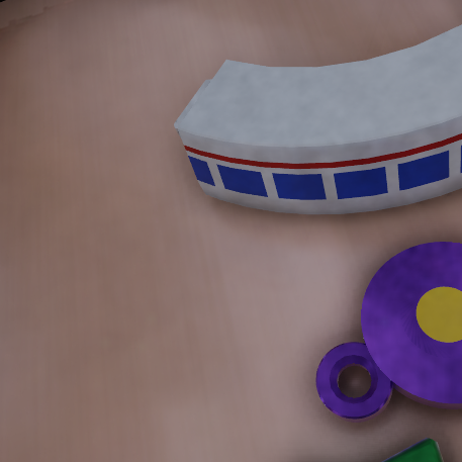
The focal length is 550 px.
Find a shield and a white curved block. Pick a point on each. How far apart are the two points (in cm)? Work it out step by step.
Shield: pixel (455, 304), depth ≈ 12.4 cm
White curved block: pixel (420, 104), depth ≈ 13.0 cm
Gap in the image plane ≈ 4.6 cm
Depth gap = 13.0 - 12.4 = 0.6 cm
Straight-line distance = sqrt(gap in the image plane^2 + depth gap^2) = sqrt(4.6^2 + 0.6^2) = 4.6 cm
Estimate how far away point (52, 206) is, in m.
0.174
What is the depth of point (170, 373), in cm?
14.0
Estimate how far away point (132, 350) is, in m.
0.145
